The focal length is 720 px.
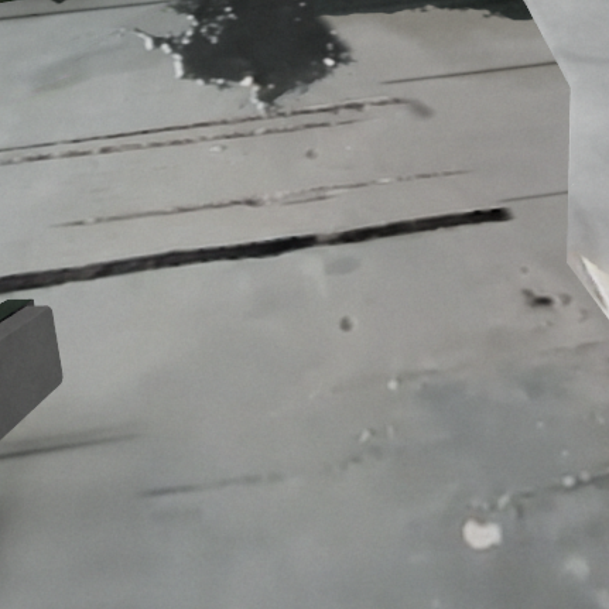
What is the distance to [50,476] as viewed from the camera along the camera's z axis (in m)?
0.303

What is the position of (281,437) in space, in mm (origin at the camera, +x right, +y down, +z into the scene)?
(-9, 54, 301)

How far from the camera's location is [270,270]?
344 mm

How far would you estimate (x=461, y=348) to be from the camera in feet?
1.026

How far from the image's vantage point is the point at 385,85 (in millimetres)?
401

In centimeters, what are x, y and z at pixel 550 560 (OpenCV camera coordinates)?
(9.2, 9.6, 26.4)

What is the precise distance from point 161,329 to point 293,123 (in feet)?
0.449

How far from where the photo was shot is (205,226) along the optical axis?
0.361m

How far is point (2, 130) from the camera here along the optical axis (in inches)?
16.01

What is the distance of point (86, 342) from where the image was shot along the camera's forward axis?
33.3cm

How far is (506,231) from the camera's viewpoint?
0.342 metres

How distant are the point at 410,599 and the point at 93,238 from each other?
22.2 centimetres

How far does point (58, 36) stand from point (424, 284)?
0.903 feet

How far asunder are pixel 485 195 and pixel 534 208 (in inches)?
1.00

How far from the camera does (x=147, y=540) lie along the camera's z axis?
0.285 meters

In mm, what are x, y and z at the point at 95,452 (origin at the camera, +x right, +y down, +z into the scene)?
(-84, 60, 306)

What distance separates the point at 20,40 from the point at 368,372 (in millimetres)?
300
